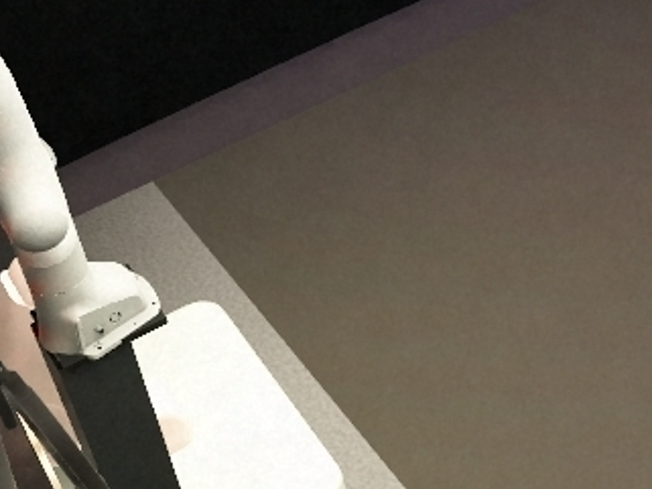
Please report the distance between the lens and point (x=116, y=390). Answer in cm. Approximately 261 centimeters.
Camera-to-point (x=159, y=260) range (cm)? Approximately 414 centimeters.
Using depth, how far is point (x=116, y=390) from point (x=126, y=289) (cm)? roughly 21 centimeters
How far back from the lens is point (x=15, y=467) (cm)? 236 centimeters, roughly.
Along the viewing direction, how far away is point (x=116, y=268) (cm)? 255 centimeters, roughly.
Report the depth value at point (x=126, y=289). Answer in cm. Approximately 252 centimeters.
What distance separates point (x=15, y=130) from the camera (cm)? Roughly 221 centimeters from the viewpoint.
